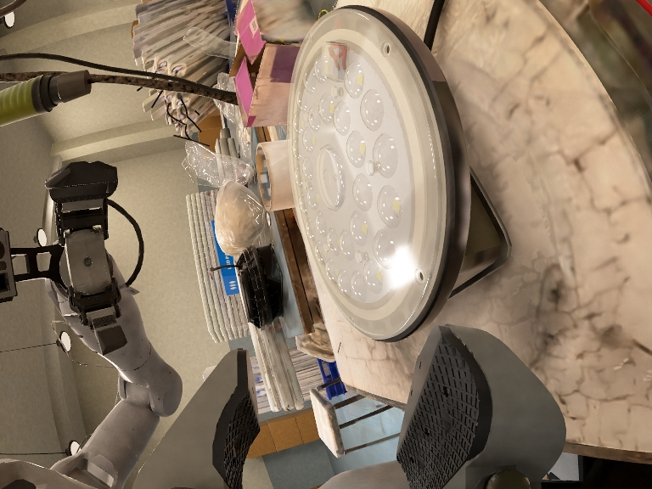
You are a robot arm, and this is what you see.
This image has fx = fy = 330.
Check which of point (589,233) and the green power screwdriver at pixel (16,96) is farther from the camera. -> green power screwdriver at pixel (16,96)
Along the viewing direction, how far away is point (164,10) in m? Just the number. -> 1.005
Looking at this photo, would you say point (464,403) is nearer to the camera than point (637,407)? Return a boolean. -> true
Which is farther out, point (584,132) or point (465,81)? -> point (465,81)
